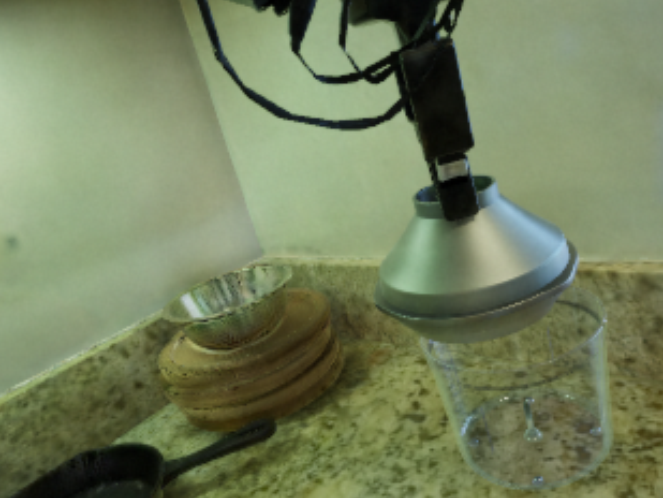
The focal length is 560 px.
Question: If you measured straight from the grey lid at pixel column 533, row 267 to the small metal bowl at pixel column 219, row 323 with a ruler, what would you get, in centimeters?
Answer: 32.4 centimeters

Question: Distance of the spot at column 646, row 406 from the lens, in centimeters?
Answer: 43.1 centimeters

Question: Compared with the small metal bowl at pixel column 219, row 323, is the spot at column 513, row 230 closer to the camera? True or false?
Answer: true

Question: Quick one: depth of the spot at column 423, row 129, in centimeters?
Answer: 28.6 centimeters

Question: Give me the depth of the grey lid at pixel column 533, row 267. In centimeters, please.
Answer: 31.6 centimeters

